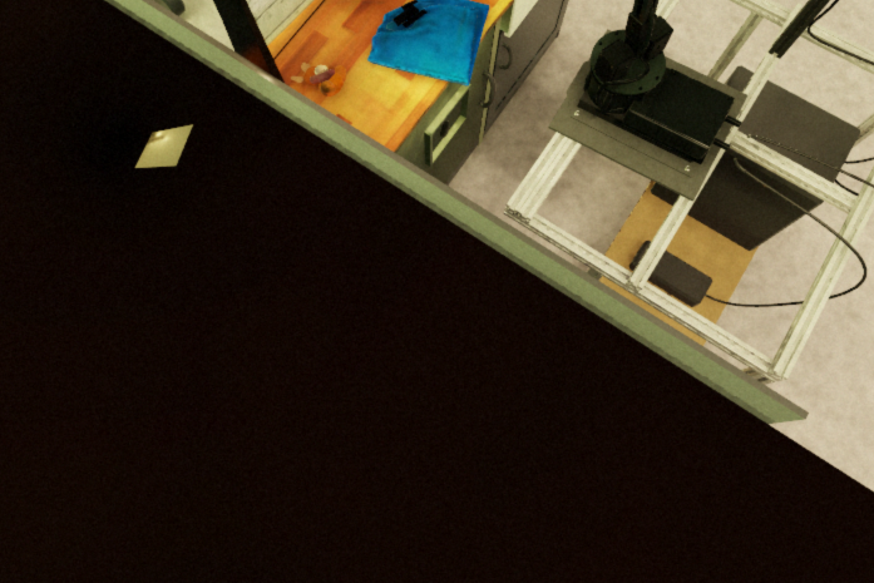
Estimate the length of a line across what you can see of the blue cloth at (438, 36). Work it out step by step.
Actual size: about 15.5 cm
Edges: (382, 22), (479, 46)
Size in the image = sqrt((479 - 382)^2 + (46 - 22)^2) = 100 px
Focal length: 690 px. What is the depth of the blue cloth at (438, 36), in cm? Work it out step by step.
Depth = focal length * actual size / size in the image = 690 * 15.5 / 100 = 107.0 cm
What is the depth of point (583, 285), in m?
0.77
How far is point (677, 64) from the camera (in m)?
1.02
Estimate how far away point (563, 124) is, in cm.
99.4
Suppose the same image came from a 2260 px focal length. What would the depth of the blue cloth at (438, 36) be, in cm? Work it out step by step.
Depth = focal length * actual size / size in the image = 2260 * 15.5 / 100 = 350.3 cm
